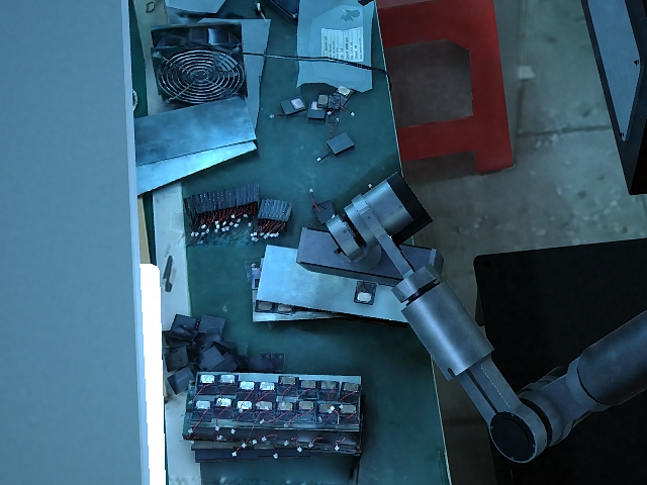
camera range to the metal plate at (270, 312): 6.7 feet
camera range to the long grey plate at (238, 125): 7.2 feet
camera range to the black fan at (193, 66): 7.1 feet
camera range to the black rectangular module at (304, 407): 6.3 feet
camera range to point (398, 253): 5.6 feet
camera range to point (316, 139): 7.2 feet
